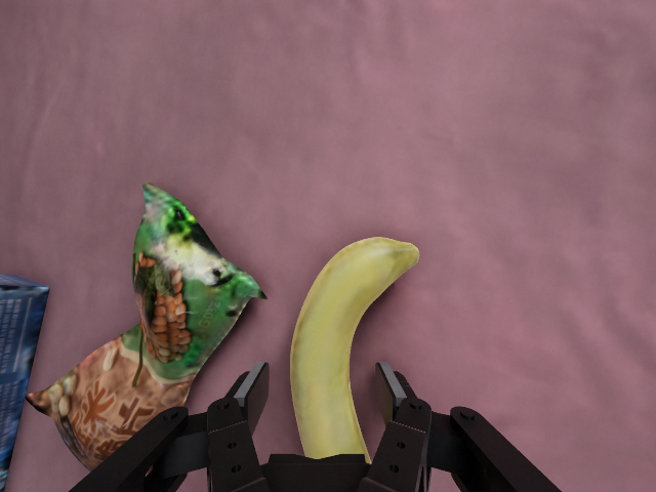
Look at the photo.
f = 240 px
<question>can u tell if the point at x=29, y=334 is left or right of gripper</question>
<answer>left</answer>
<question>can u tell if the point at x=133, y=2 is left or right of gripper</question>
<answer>left</answer>
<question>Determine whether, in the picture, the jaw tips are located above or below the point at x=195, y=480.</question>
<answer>above</answer>
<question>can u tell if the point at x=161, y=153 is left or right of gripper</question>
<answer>left</answer>
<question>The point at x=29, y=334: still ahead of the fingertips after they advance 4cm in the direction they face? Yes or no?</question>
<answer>yes</answer>
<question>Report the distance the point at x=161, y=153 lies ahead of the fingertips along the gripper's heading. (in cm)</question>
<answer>roughly 4.2cm</answer>
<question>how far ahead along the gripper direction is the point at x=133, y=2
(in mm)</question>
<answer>roughly 49mm</answer>
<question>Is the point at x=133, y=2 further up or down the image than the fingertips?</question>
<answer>up</answer>
